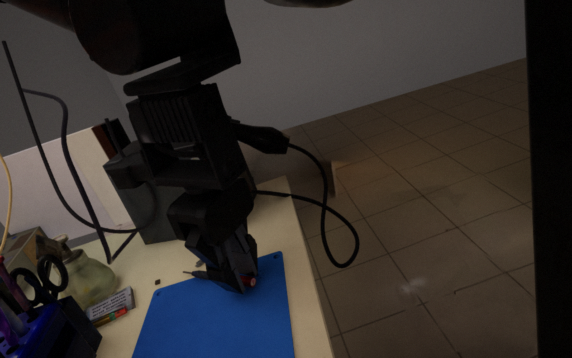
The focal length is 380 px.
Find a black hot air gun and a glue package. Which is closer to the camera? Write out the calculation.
Black hot air gun: pixel (263, 140), depth ≈ 65.4 cm
Glue package: pixel (93, 311), depth ≈ 52.4 cm
Depths: 52.4 < 65.4
Closer to the camera: glue package
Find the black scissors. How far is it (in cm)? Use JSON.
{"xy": [39, 271], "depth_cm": 41.7}
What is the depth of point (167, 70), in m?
0.369
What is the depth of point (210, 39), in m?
0.371
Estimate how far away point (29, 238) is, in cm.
73.3
